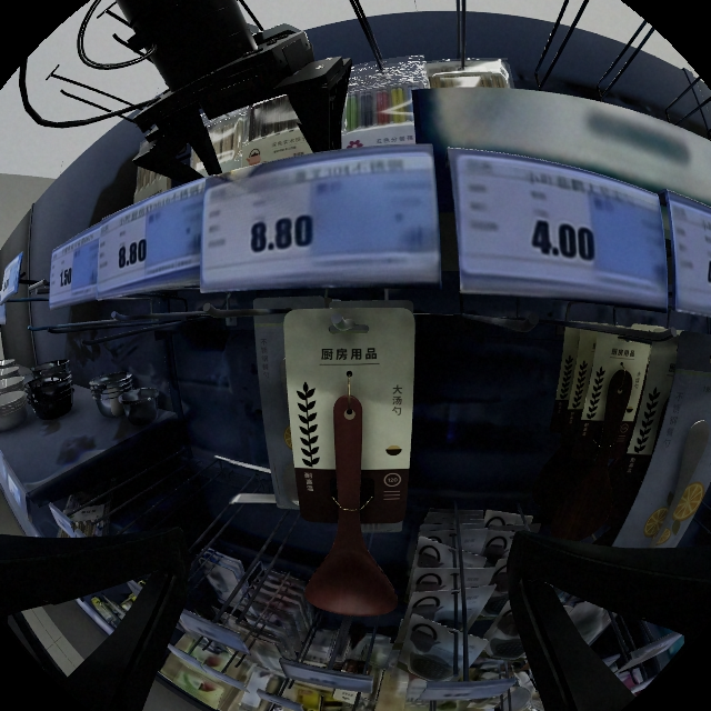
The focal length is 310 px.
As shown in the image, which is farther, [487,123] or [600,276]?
[487,123]

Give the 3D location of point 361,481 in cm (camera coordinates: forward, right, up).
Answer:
(17.7, 0.4, -7.7)

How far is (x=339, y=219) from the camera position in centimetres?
8.4

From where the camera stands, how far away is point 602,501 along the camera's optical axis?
0.24 m

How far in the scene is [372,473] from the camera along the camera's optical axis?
17.6 centimetres

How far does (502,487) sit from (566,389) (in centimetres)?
25.5

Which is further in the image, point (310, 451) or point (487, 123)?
point (310, 451)

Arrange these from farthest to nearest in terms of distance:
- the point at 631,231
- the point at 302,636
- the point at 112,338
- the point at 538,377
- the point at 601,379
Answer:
the point at 302,636
the point at 538,377
the point at 112,338
the point at 601,379
the point at 631,231

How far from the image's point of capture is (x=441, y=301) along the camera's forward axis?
0.44 m

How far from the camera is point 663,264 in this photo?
6.2 centimetres

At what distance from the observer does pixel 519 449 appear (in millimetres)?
447

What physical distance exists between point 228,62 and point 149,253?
0.11 m

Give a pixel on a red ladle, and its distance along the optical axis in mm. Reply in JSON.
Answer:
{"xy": [332, 403], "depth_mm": 168}

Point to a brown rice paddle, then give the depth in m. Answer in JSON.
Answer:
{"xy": [610, 433], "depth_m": 0.225}

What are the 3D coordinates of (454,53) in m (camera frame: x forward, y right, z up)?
(0.325, 0.173, 0.525)

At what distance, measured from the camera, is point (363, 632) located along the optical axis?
66.9 cm

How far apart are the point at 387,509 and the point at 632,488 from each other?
209mm

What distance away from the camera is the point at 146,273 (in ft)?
0.35

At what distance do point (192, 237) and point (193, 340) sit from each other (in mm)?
546
